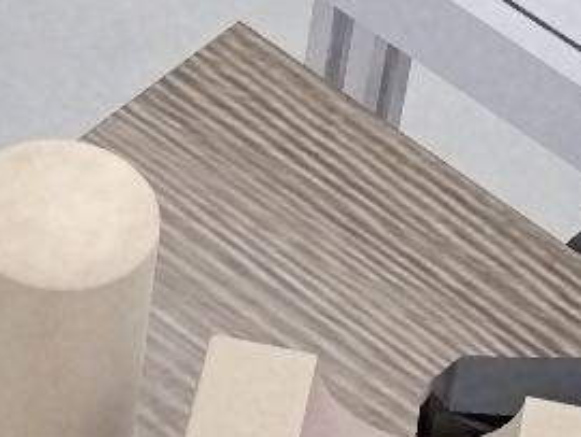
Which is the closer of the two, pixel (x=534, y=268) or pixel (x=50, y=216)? Pixel (x=50, y=216) is nearer.
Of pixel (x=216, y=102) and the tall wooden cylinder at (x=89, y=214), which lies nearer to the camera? Looks like the tall wooden cylinder at (x=89, y=214).
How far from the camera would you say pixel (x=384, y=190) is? Somewhere near 0.721 m.
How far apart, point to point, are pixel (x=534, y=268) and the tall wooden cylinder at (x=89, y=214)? Close to 0.146 m.
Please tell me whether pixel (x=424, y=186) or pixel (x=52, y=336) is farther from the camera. Looks like pixel (x=424, y=186).
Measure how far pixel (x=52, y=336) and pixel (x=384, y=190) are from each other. Best guess: 0.148 m.
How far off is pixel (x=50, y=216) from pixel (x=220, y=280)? Close to 0.120 m.
